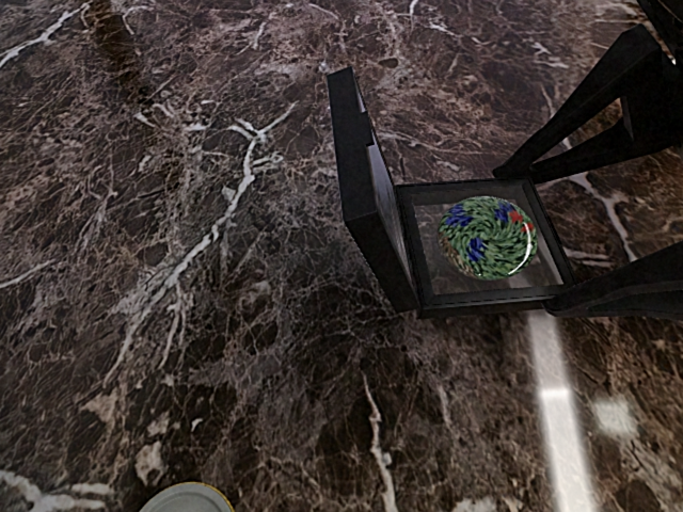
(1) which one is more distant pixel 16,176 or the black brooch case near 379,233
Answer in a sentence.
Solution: Looking at pixel 16,176 and the black brooch case near 379,233, the one further back is pixel 16,176.
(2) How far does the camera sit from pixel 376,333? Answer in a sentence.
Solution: From the viewpoint of this photo, pixel 376,333 is 21.2 centimetres away.
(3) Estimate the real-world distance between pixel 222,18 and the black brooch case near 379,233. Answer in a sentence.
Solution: Going straight from pixel 222,18 to the black brooch case near 379,233 covers 37.8 centimetres.
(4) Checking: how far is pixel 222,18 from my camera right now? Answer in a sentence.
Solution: Measured from the camera, pixel 222,18 is 40.3 centimetres away.
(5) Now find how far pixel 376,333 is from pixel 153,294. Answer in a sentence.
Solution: Going straight from pixel 153,294 to pixel 376,333 covers 12.1 centimetres.
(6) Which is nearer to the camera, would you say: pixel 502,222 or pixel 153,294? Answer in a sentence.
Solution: Of pixel 502,222 and pixel 153,294, the one in front from the camera's view is pixel 502,222.
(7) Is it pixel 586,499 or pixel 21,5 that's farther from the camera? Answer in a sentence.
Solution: Comparing how far pixel 586,499 and pixel 21,5 are from the camera, the farther is pixel 21,5.
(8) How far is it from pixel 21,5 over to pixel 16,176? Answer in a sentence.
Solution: Measured point to point, pixel 21,5 and pixel 16,176 are 26.4 centimetres apart.
